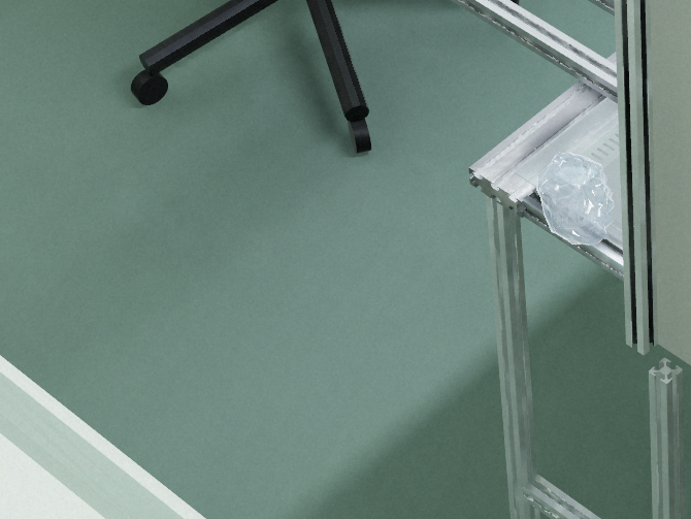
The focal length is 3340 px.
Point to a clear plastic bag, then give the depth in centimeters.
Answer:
[570,179], 406.4 centimeters

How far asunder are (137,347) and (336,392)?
320 mm

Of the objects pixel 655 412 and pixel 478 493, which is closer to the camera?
pixel 655 412

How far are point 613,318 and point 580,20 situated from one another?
2.134 feet

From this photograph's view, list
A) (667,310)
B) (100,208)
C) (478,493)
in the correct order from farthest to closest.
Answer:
(100,208) > (478,493) > (667,310)

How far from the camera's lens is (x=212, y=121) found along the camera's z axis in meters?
5.352

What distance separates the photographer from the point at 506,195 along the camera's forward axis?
4119 millimetres

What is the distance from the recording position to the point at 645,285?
393.9 cm

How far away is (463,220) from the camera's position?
5.160 m

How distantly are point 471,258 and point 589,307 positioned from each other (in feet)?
0.683

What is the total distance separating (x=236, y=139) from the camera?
5.319m

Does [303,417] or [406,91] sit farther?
[406,91]

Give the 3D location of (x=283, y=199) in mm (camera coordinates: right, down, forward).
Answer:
(-97, -93, 5222)

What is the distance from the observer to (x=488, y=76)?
536.8 cm

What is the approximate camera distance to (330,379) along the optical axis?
4965 mm

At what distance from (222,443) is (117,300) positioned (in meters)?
0.337

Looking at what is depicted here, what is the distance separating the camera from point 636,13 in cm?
361.4

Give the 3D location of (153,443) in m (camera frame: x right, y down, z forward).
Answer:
(-0.281, 0.268, 4.911)
